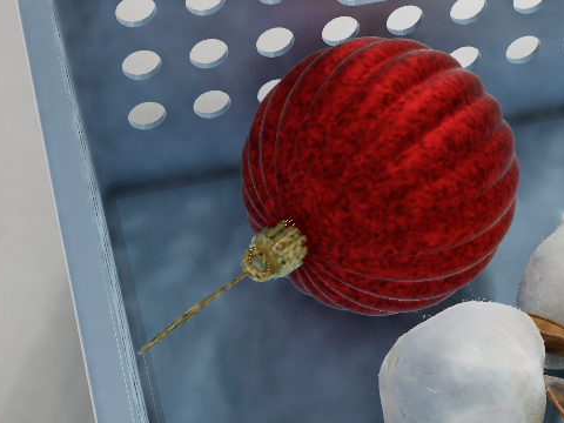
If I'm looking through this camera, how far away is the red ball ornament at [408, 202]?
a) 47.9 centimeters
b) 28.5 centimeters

b

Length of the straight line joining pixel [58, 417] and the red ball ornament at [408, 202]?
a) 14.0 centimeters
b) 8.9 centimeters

b

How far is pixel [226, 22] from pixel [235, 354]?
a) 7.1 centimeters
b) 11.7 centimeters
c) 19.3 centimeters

a

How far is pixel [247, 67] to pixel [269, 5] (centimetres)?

1.8 centimeters

